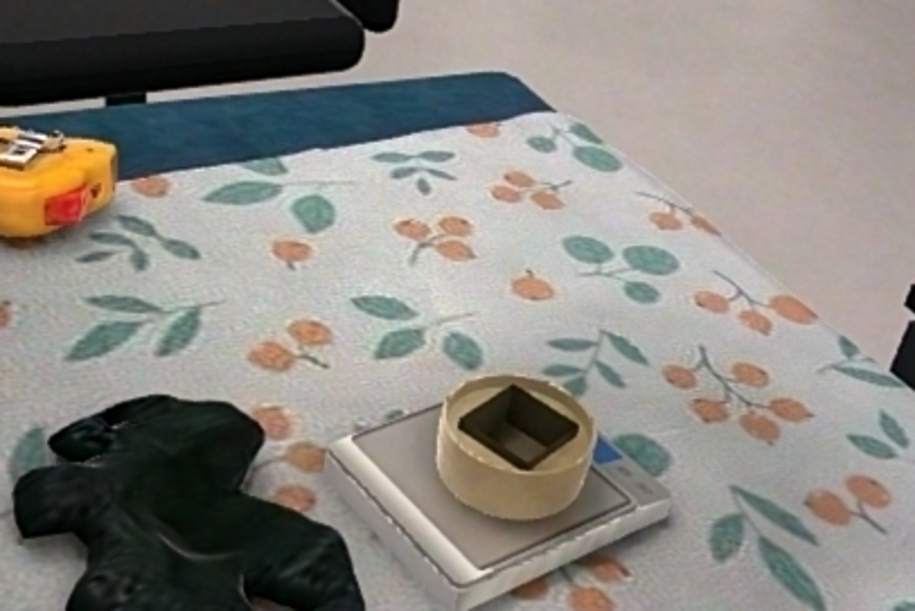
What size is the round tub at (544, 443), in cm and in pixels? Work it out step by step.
Actual span ≈ 6.6 cm
Opposite edges: (439, 427), (590, 465)
Apparent span = sqrt((590 - 439)^2 + (465 - 427)^2) = 156 px
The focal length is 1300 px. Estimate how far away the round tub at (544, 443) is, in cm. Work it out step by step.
Depth = focal length * actual span / apparent span = 1300 * 6.6 / 156 = 55.0 cm
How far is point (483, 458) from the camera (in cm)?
54.7
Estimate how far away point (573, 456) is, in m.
0.56
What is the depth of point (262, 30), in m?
1.50
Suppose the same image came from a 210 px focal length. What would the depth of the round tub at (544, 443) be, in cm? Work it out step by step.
Depth = focal length * actual span / apparent span = 210 * 6.6 / 156 = 8.9 cm
